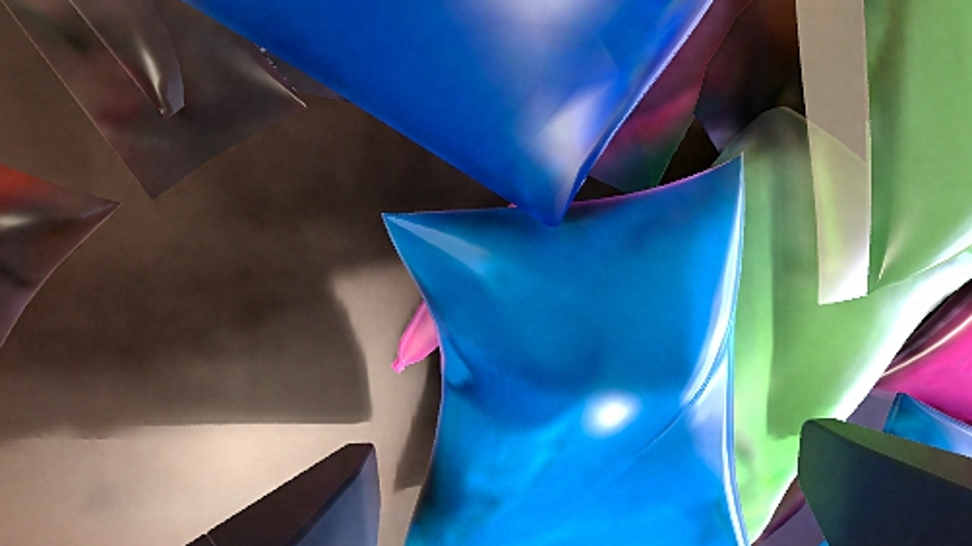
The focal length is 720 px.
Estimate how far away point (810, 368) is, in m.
0.11
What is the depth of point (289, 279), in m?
0.11
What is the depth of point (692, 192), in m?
0.10
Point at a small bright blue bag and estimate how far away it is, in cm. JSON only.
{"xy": [643, 384], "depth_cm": 9.3}
